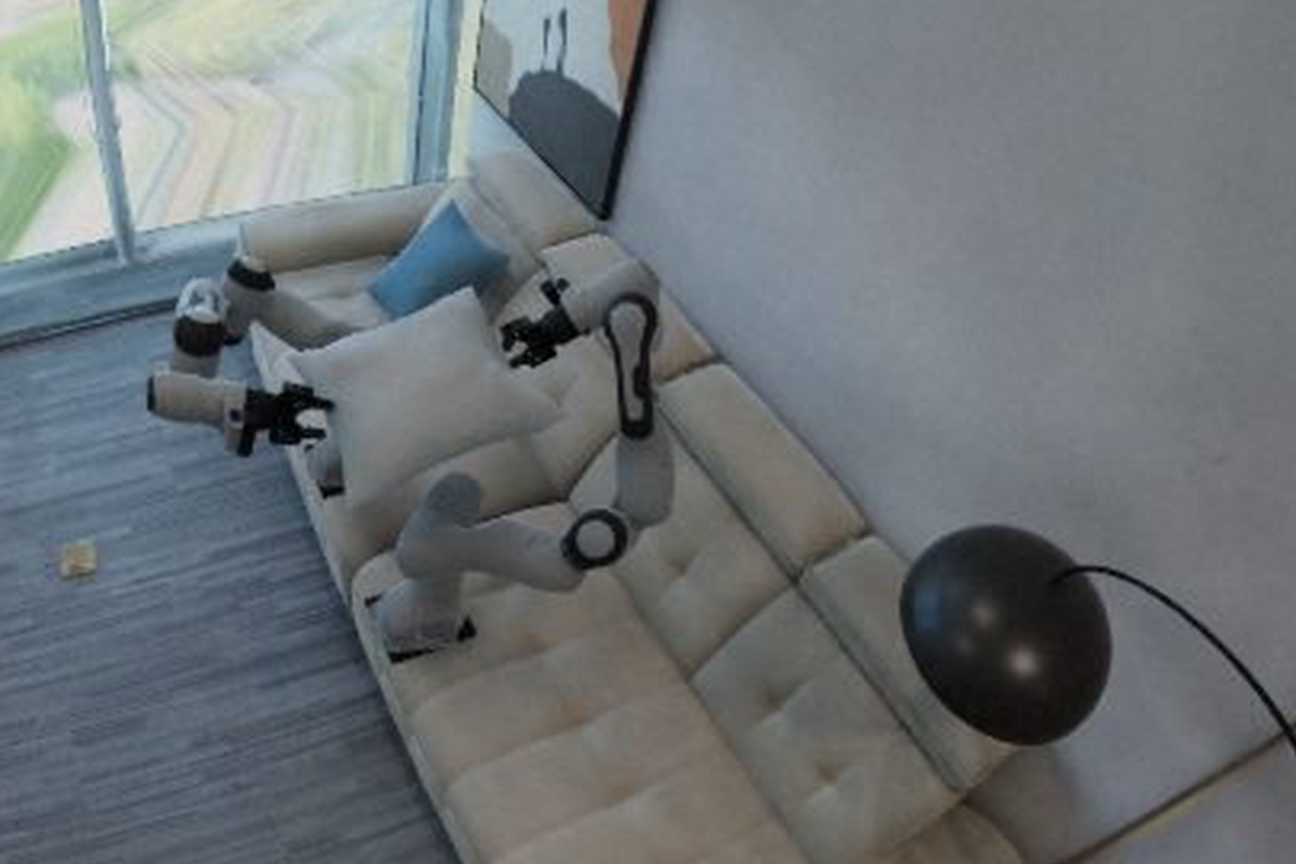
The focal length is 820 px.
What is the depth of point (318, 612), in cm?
220.0
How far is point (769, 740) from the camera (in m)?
1.627
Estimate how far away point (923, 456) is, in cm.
158.6
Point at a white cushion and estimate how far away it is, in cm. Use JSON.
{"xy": [449, 376], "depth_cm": 145.6}
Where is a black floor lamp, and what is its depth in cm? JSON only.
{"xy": [980, 648], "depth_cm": 98.0}
